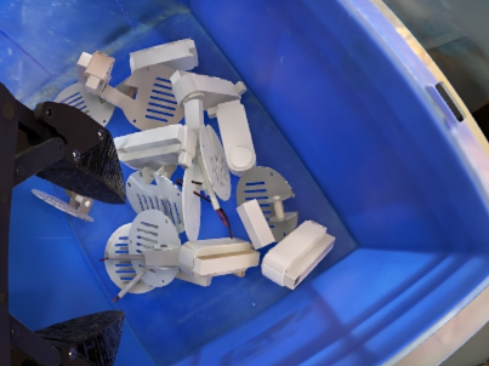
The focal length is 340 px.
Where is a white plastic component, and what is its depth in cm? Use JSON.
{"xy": [239, 150], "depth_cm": 30.4}
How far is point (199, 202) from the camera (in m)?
0.331
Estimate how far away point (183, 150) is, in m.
0.265
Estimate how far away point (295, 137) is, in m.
0.313
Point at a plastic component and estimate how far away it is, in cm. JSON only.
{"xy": [217, 253], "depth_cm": 28.4}
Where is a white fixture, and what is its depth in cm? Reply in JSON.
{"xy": [194, 175], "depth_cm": 29.9}
